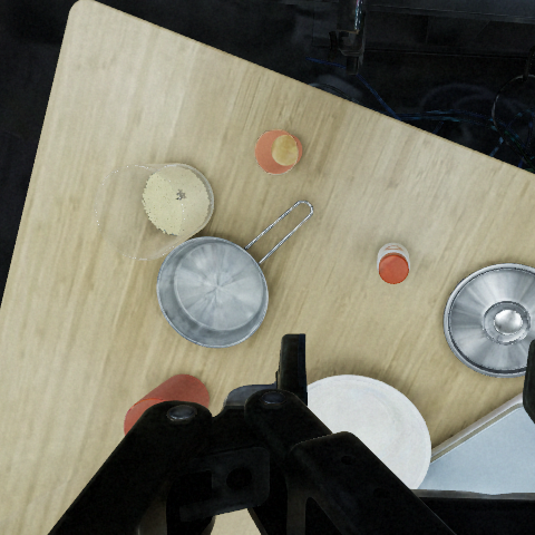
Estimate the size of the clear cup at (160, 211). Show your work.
Physical size ≈ 11.6 cm
Edges: (94, 213), (212, 210)
Size in pixels = √((212 - 94)² + (213 - 210)²) = 118 px
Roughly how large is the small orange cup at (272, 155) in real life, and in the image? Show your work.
Physical size ≈ 4.3 cm
Edges: (260, 168), (293, 135)
Size in pixels = √((293 - 260)² + (168 - 135)²) = 47 px
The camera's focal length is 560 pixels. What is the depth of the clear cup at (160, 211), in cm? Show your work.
Distance = focal length · physical size / size in pixels = 560 · 11.6 / 118 = 55.1 cm
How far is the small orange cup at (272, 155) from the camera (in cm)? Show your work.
Distance = focal length · physical size / size in pixels = 560 · 4.3 / 47 = 51.2 cm
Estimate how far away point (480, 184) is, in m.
0.534
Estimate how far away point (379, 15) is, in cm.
113.6
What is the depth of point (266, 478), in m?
0.114
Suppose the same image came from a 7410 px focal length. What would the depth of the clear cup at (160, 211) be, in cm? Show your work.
Distance = focal length · physical size / size in pixels = 7410 · 11.6 / 118 = 728.4 cm
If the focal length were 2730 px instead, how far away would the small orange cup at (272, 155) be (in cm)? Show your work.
Distance = focal length · physical size / size in pixels = 2730 · 4.3 / 47 = 249.8 cm
